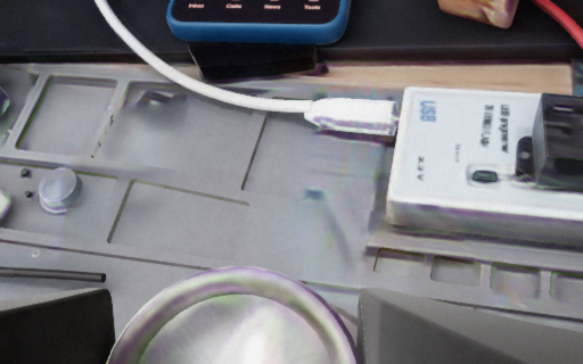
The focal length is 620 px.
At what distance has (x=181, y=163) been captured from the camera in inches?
9.86

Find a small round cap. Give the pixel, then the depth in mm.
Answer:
(59, 196), 244 mm

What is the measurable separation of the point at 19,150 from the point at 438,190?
175mm

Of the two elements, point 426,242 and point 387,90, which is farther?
point 387,90

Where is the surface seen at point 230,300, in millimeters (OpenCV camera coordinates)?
(-7, 14, 70)

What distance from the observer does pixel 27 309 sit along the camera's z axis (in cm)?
4.8

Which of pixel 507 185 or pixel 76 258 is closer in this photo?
pixel 507 185

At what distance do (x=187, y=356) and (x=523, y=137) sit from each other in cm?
17.2

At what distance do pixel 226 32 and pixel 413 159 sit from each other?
0.334 ft

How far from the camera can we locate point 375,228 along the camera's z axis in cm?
22.1

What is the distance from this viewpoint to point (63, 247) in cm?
23.6

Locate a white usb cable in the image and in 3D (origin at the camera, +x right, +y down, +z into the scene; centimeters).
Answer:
(289, 106), at (-0.1, -3.0, 24.3)

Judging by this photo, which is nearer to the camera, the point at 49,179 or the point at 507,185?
the point at 507,185

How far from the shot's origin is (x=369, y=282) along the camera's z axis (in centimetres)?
21.1

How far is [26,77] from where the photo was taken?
0.945ft

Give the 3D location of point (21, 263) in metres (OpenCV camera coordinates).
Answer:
(-0.104, 0.031, 0.238)

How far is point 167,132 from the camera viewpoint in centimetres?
25.9

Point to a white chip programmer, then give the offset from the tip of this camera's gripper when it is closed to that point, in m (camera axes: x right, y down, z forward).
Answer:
(464,157), offset (0.065, -0.027, 0.137)

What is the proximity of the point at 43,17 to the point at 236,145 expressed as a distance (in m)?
0.123

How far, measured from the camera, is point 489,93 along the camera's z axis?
0.221 meters
